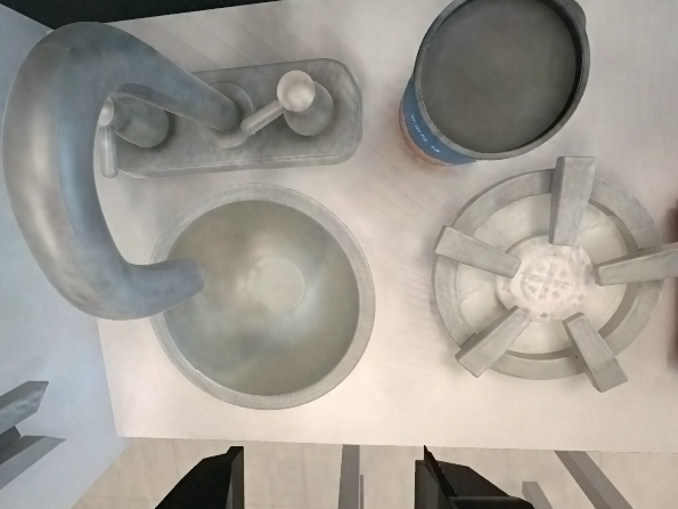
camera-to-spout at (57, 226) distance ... 3.4 inches
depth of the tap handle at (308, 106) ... 6.9 inches
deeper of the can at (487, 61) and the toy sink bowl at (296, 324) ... the toy sink bowl
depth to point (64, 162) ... 3.4 inches
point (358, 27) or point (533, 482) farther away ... point (533, 482)
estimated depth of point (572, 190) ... 8.2 inches
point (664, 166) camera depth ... 8.9 inches
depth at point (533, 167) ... 9.1 inches
